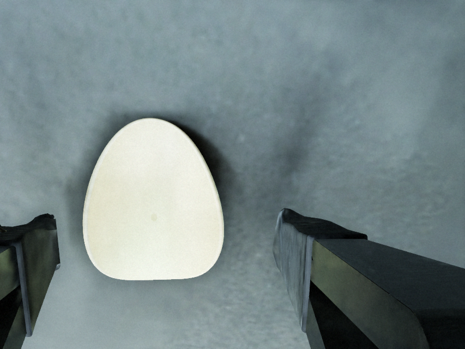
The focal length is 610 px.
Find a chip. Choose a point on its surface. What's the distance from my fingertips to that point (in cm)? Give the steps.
Where the fingertips would meet: at (166, 223), depth ≈ 15.6 cm
Chip: at (125, 226), depth ≈ 15.8 cm
Forward = object depth - fingertip depth = 15.8 - 15.6 = 0.2 cm
Right of the fingertips ≈ -1.1 cm
Down from the fingertips ≈ 0.1 cm
Total distance = sqrt(forward^2 + right^2 + down^2) = sqrt(0.2^2 + (-1.1)^2 + 0.1^2) = 1.1 cm
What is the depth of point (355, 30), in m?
0.143
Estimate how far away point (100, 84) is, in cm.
14.8
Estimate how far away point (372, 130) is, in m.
0.156
